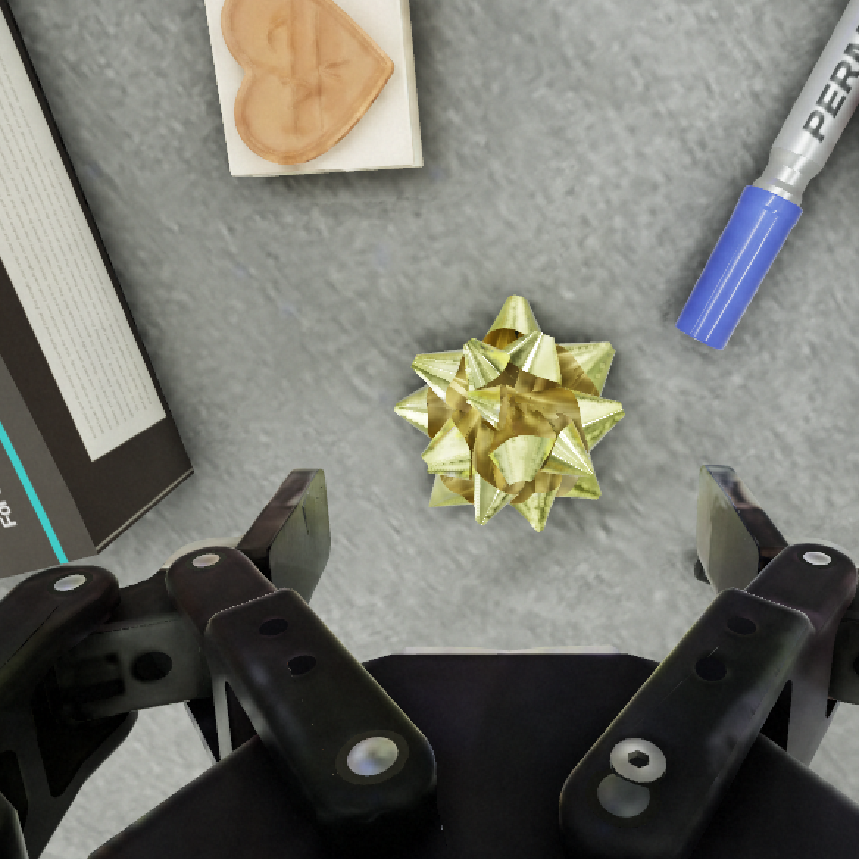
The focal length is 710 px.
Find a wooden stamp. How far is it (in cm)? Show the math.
Position in the image: (299, 99)
Endpoints: (216, 76), (413, 59)
Span in the image = √((413 − 216)² + (76 − 59)²) = 198 px
Real span ≈ 5.2 cm
Distance = focal length × real span / span in the image = 710 × 5.2 / 198 = 18.6 cm
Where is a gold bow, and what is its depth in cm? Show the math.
Position in the image: (533, 442)
Endpoints: (475, 517), (539, 328)
Span in the image = √((539 − 475)² + (517 − 328)²) = 200 px
Real span ≈ 5.8 cm
Distance = focal length × real span / span in the image = 710 × 5.8 / 200 = 20.6 cm
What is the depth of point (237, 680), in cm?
8.3
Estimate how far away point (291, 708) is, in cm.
7.5
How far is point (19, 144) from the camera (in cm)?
19.3
